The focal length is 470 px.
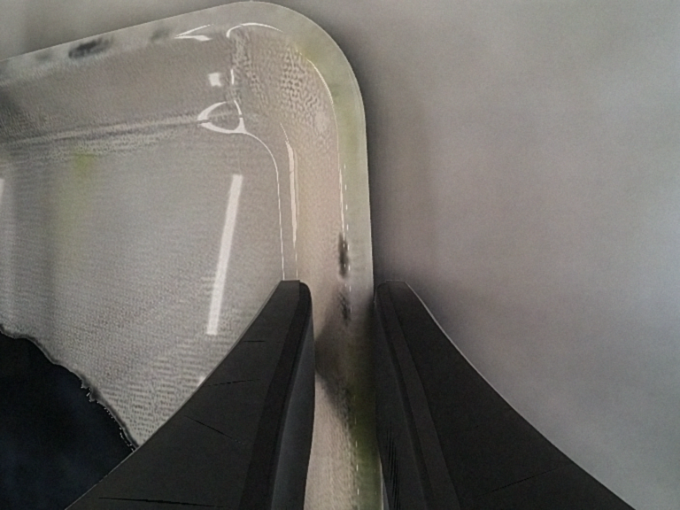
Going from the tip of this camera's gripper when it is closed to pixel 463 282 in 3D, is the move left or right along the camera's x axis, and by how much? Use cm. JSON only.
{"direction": "right", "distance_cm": 2.3}

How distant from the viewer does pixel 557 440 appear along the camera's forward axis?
8.6cm

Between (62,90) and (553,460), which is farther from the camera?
(62,90)

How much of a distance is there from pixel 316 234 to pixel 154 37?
53mm

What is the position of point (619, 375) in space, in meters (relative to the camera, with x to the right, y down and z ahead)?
(0.049, 0.021, 0.082)

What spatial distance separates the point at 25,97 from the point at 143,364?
7.2 centimetres

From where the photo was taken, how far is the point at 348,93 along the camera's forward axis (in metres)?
0.082

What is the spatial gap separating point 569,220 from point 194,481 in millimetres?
73

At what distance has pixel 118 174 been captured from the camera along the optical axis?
0.374ft

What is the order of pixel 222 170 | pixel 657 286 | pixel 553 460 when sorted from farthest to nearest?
1. pixel 222 170
2. pixel 657 286
3. pixel 553 460

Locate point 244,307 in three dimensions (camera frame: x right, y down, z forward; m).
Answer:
(-0.021, 0.011, 0.102)

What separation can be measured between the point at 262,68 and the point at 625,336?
83mm

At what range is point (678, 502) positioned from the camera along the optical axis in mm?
80

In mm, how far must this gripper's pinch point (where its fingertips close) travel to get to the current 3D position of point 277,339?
27

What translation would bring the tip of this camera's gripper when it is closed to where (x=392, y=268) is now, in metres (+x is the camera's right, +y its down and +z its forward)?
(0.010, -0.010, 0.008)

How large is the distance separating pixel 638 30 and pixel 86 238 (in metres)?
0.125

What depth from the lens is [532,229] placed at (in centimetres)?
8.6

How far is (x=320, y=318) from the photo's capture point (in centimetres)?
9.1

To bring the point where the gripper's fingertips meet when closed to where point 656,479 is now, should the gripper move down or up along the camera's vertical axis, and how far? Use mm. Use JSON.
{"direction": "down", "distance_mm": 26}

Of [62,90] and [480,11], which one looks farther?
[62,90]

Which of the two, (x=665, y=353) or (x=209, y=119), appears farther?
(x=209, y=119)

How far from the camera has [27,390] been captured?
12.6 centimetres

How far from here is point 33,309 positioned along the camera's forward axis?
12.5 centimetres

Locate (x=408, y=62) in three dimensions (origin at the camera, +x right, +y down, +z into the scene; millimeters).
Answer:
(13, -38, 92)

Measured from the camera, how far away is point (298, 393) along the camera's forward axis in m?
0.062

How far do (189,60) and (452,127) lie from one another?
5.6 centimetres

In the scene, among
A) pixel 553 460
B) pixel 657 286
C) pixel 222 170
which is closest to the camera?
pixel 553 460
